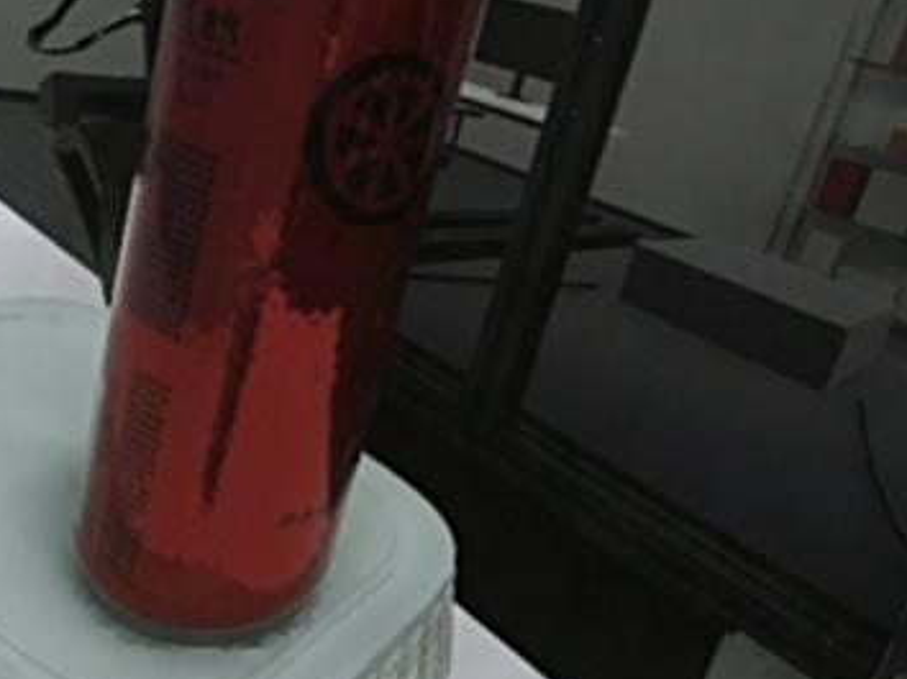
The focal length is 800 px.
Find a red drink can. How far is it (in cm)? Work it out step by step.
Pixel: (201, 431)
Edge pixels: (128, 213), (409, 278)
Apparent size = sqrt((409 - 128)^2 + (278 - 213)^2) = 288 px
True size ≈ 5.3 cm
Depth = focal length * true size / apparent size = 800 * 5.3 / 288 = 14.7 cm
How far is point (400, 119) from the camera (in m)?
0.135
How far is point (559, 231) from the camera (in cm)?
49.1
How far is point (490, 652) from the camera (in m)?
0.323
